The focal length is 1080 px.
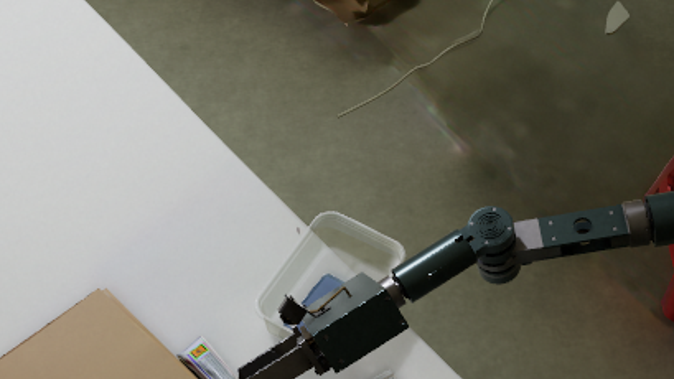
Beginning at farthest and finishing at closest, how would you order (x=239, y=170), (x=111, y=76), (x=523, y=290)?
(x=523, y=290) → (x=111, y=76) → (x=239, y=170)

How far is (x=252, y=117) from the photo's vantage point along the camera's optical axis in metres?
2.509

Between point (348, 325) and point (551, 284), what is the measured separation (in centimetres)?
133.7

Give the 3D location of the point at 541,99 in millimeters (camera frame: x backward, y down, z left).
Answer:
(-2608, -215, -488)

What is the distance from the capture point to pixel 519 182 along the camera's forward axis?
2.441 metres

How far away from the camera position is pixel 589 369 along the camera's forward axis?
2.147m

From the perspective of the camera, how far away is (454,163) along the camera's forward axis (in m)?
2.461

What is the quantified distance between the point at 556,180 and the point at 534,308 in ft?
1.172

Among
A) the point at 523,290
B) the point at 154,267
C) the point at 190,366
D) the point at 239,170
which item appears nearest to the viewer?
the point at 190,366

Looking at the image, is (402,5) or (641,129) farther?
(402,5)

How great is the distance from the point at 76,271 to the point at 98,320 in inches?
3.53

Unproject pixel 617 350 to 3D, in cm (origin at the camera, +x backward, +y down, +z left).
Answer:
(-218.0, 32.2, -56.0)

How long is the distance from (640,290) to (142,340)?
1.352 metres

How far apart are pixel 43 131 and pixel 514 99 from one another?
143.0 cm

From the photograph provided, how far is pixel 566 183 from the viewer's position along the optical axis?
2447 mm

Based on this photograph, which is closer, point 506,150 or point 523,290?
point 523,290

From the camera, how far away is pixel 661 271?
2312 millimetres

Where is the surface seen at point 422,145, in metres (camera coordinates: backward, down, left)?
(-2.489, -0.100, -0.196)

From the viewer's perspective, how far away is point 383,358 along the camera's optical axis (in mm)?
1257

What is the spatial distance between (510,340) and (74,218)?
43.36 inches

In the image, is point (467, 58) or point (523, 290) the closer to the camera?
point (523, 290)

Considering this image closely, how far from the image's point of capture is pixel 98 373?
47.20 inches

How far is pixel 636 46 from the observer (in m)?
2.747
